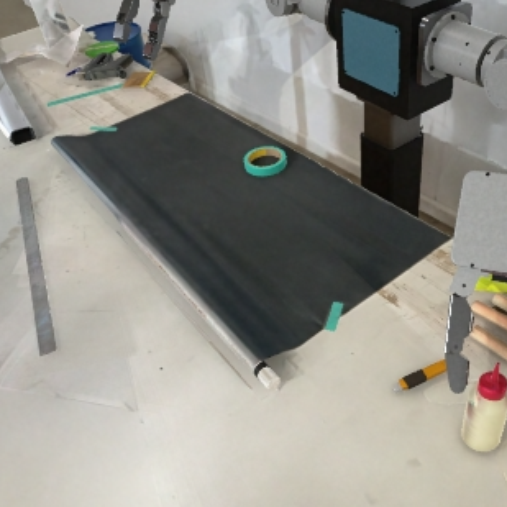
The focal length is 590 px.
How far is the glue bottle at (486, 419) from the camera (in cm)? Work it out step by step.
Actual span ≈ 5.2 cm
Edge pixels: (464, 413), (505, 424)
Apparent span = √((505 - 464)² + (424 - 413)²) = 42 px
Depth = focal length · actual span / apparent span = 590 · 5.2 / 42 = 73.0 cm
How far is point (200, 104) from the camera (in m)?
1.580
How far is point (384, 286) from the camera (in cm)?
102.7
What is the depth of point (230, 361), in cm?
93.3
